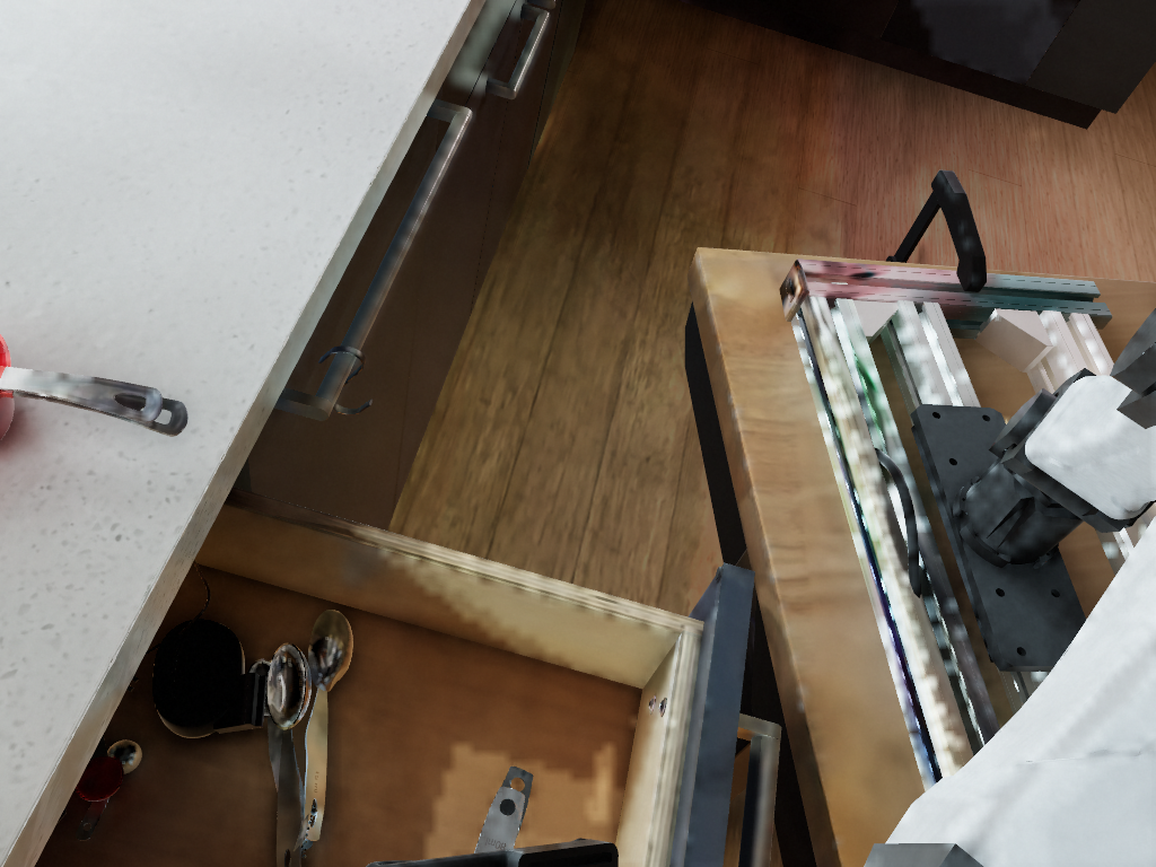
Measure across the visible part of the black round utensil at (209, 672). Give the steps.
Actual size: about 6.6 cm
Edge pixels: (209, 620), (209, 733)
Apparent size = 733 - 620 = 113 px
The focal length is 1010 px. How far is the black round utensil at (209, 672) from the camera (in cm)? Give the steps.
Distance = focal length * actual size / apparent size = 1010 * 6.6 / 113 = 59.0 cm
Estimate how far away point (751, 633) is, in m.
0.73
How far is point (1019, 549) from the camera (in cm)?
64.0
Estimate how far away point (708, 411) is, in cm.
83.5
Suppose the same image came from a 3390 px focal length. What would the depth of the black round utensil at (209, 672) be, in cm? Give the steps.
Distance = focal length * actual size / apparent size = 3390 * 6.6 / 113 = 198.0 cm
